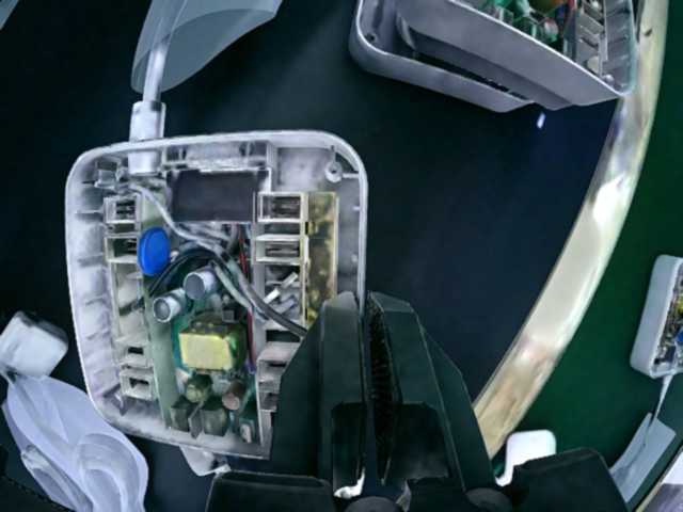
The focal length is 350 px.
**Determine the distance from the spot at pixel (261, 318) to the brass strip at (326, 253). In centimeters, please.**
About 2.7 centimeters.

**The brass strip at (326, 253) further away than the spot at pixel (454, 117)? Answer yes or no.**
No.

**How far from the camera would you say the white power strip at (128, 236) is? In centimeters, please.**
It's about 9.5 centimeters away.

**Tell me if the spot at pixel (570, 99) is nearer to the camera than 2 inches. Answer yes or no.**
No.

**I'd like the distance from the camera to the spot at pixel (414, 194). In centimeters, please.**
Depth: 17.1 centimeters.

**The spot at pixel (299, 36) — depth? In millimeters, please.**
Maybe 151 millimeters.

